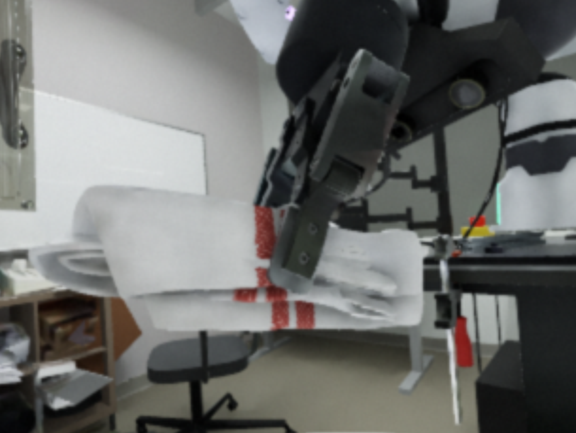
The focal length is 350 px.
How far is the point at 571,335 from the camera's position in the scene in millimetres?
468

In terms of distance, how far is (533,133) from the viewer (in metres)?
0.551

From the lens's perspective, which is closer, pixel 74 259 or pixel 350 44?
pixel 74 259

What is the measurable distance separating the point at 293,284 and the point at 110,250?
77 mm

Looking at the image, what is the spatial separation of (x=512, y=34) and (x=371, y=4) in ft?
0.266

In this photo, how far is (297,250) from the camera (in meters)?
0.152

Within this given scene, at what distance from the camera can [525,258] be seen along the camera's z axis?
478 millimetres

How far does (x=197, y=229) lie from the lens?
0.149m

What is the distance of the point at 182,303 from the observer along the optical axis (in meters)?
0.147

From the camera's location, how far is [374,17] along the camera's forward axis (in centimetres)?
19.0

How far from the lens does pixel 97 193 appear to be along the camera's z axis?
0.146 metres

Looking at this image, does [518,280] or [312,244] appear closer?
[312,244]

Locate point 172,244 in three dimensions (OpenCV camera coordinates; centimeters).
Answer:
(-4.8, 1.2, 14.3)

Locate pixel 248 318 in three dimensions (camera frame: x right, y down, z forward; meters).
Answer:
(-0.019, 0.047, 0.159)

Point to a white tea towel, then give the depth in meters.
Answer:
(193, 237), 0.147 meters

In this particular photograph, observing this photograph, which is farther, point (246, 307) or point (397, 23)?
point (397, 23)

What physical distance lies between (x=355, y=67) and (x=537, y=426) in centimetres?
59.1

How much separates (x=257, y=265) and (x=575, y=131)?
1.974ft
